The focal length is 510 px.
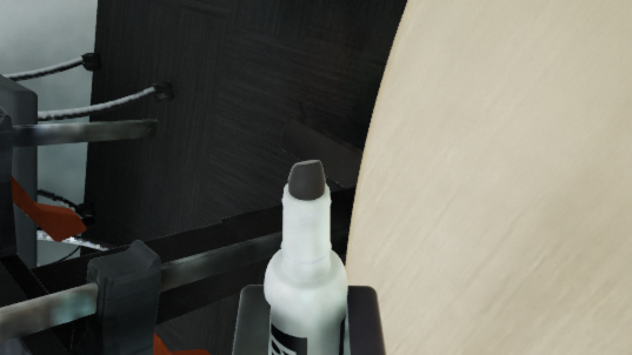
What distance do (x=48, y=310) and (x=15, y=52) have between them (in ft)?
4.703

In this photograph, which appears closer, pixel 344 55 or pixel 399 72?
pixel 399 72

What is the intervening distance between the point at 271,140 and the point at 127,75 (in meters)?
0.601

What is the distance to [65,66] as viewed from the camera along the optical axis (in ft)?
4.830

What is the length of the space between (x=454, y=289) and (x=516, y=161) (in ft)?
0.173

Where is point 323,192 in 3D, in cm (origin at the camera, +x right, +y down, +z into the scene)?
(0.1, 0.2, 8.7)

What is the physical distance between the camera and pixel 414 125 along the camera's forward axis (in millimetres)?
194

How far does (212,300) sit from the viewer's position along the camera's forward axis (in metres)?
0.507

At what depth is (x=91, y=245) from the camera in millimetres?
1273

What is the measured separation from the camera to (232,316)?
4.338 ft

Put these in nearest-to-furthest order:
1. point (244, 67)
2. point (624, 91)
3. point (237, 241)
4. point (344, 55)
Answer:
point (624, 91) < point (237, 241) < point (344, 55) < point (244, 67)

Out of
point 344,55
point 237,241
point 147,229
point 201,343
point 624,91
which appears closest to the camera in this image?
point 624,91

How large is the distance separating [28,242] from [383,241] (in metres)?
1.205

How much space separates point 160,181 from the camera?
4.777 ft

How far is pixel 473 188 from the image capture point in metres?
0.183

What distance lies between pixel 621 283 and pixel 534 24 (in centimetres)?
8.4

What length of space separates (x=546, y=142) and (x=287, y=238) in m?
0.111

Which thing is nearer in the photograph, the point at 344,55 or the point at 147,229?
the point at 344,55

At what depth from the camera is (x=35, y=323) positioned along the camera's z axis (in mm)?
255

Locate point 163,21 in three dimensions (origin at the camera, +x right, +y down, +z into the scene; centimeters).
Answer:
(-40.8, -41.6, 136.8)

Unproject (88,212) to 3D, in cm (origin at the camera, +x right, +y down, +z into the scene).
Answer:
(-75.3, 11.5, 168.2)

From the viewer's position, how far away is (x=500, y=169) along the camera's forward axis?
17.6 centimetres

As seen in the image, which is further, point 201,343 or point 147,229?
point 147,229
